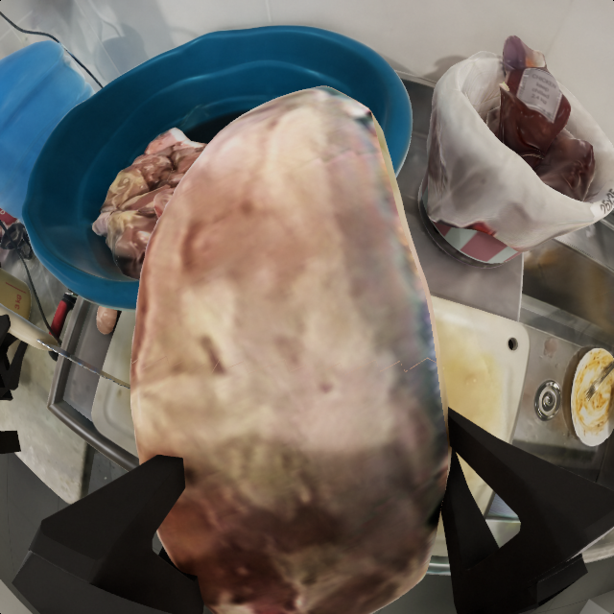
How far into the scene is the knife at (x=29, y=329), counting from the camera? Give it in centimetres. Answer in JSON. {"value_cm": 20.1}
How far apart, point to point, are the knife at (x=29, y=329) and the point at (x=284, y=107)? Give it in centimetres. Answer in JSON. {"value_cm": 30.0}
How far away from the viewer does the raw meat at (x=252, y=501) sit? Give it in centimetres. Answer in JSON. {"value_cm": 6.9}
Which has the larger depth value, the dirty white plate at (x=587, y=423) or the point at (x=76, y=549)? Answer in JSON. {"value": "dirty white plate at (x=587, y=423)"}
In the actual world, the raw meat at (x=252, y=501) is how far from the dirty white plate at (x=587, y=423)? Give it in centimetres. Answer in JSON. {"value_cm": 83.6}
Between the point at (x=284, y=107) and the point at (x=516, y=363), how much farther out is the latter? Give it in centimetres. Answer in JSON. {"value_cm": 19.3}
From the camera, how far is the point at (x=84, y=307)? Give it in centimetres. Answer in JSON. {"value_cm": 34.4}
